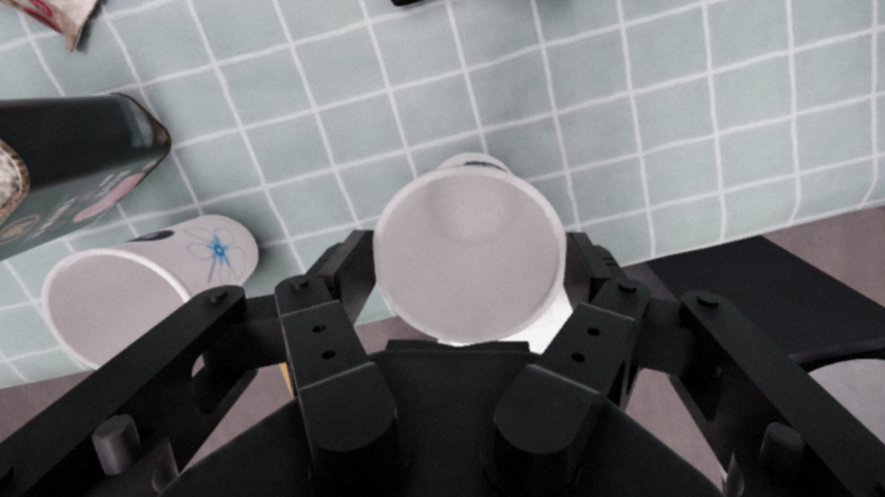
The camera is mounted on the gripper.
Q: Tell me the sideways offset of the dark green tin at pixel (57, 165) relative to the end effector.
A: left 7.5 in
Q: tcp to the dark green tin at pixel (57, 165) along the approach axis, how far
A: around 1.5 in
